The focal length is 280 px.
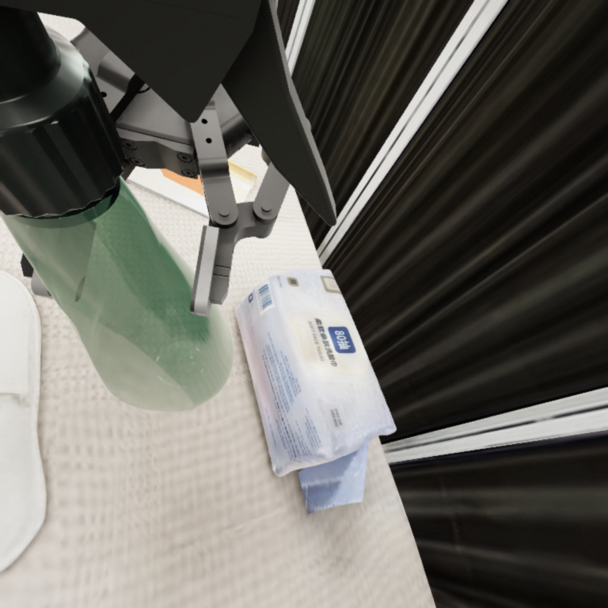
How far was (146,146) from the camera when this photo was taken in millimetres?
125

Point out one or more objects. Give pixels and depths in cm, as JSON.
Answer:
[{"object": "blue tissue pack", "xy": [287, 313], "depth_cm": 29.4}]

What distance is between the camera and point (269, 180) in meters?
0.131

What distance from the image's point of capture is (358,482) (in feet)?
0.771

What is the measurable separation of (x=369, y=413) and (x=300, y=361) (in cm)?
8.2

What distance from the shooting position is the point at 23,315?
28.2cm

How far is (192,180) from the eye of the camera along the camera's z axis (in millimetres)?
476

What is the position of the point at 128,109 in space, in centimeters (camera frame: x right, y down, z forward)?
(-7.5, -8.3, 12.1)

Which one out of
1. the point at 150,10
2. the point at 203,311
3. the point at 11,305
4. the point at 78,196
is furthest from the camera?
the point at 11,305

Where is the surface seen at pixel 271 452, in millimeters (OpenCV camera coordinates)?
(-33, 154, 294)

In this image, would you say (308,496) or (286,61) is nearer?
(286,61)

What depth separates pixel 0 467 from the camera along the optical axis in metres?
0.224

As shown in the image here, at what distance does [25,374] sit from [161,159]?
0.856ft

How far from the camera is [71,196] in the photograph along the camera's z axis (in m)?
0.053

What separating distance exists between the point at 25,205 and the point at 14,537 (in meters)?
0.296

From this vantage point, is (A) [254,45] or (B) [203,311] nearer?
(A) [254,45]

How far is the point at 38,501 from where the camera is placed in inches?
8.74

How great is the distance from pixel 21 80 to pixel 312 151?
0.045 m
